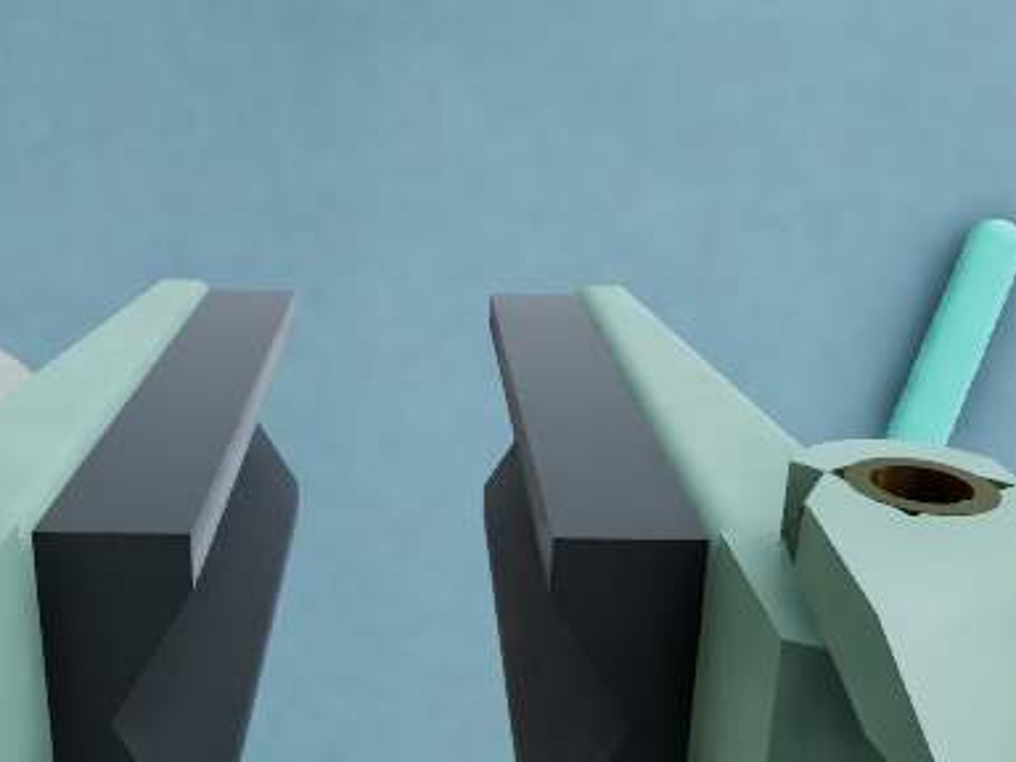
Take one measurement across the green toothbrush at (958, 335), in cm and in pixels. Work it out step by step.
Real size ~ 1.1 cm
Endpoints: (931, 324), (986, 346)
Size in the image = sqrt((986 - 931)**2 + (346 - 324)**2) = 59 px
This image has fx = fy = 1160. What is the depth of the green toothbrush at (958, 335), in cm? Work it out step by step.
Depth = focal length * real size / size in the image = 1160 * 1.1 / 59 = 21.6 cm
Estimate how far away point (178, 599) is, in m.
0.056
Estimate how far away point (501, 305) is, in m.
0.098
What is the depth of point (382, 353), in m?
0.238
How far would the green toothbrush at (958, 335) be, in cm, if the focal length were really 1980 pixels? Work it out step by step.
Depth = focal length * real size / size in the image = 1980 * 1.1 / 59 = 36.9 cm
